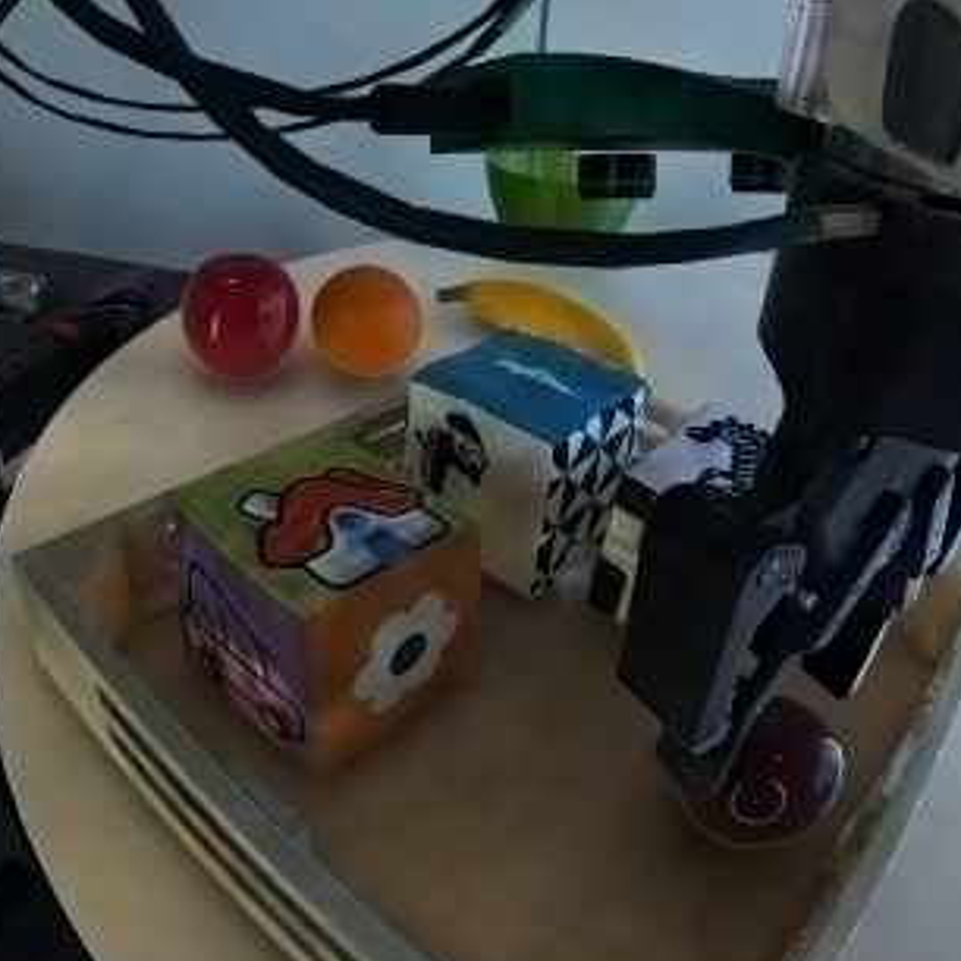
Find the depth of the colorful plush cube located at x=331, y=598. -> Estimated at 235 mm.
Tell me the width of the colorful plush cube located at x=331, y=598 in the real world. -> 109 mm wide.
Please tell me the depth of the red apple as seen from the camera. -> 487 mm, roughly.
Camera-to-orange fruit range? -> The camera is 500 mm from the orange fruit.
How much is the width of the orange fruit? -> 71 mm or so.
